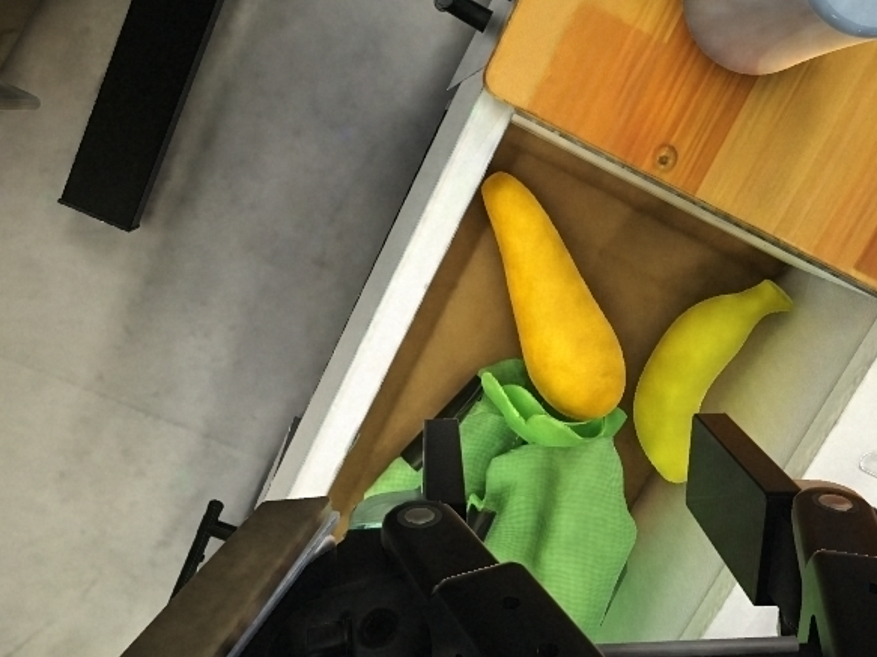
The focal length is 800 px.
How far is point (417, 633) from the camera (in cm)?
11.8
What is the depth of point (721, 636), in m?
0.297
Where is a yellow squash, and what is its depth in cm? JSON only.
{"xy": [575, 345], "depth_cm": 31.3}
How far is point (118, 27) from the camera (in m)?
0.755
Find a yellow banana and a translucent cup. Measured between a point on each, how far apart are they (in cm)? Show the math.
Yellow banana: pixel (664, 384), depth ≈ 34.6 cm
Translucent cup: pixel (763, 15), depth ≈ 20.2 cm
Gap across the image ≈ 10.5 cm
Depth gap = 34.6 - 20.2 = 14.4 cm
Distance = √(gap across the image² + depth gap²) = √(10.5² + 14.4²) = 17.8 cm
